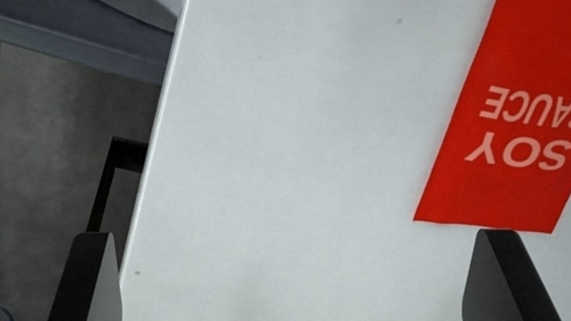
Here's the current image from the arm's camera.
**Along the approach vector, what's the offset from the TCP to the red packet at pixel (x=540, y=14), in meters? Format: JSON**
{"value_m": 0.086}

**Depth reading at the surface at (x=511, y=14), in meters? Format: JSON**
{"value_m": 0.203}

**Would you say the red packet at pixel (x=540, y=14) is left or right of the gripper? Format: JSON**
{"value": "right"}

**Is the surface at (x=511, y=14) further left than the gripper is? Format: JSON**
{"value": false}

